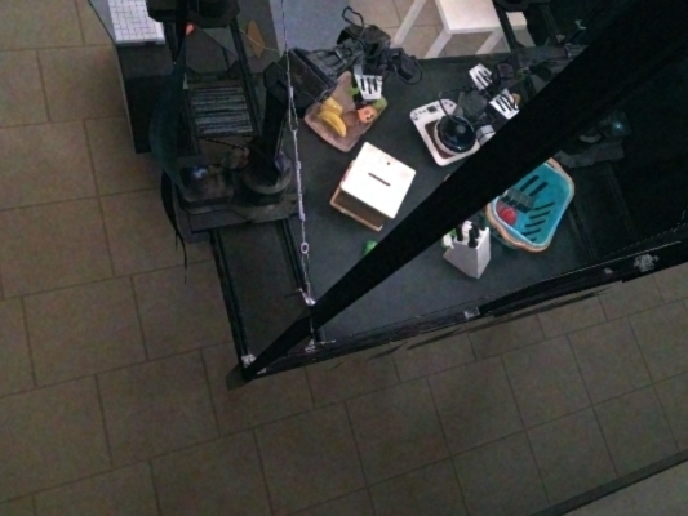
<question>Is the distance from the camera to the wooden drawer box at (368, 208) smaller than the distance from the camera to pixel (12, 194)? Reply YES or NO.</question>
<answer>YES</answer>
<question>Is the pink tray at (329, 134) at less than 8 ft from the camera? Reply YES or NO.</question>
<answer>YES</answer>
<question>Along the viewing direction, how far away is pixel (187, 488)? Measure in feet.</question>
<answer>6.1</answer>
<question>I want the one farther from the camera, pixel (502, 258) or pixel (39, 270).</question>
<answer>pixel (39, 270)</answer>
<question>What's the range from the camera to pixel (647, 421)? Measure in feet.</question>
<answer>7.9</answer>
